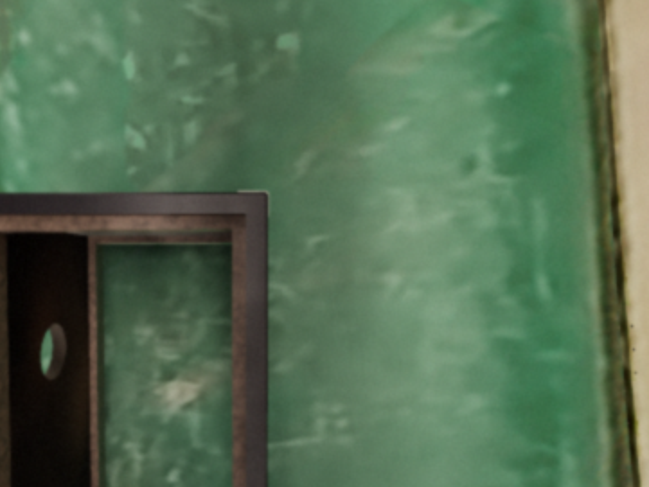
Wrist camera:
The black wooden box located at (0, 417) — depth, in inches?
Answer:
4.5 inches
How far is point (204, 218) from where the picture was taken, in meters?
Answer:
0.127 meters
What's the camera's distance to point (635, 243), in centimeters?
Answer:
30.9 centimeters
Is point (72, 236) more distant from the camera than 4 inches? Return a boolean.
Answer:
True
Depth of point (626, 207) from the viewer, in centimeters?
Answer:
30.9 centimeters
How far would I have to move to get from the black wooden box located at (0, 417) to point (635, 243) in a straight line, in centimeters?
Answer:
36.7 centimeters
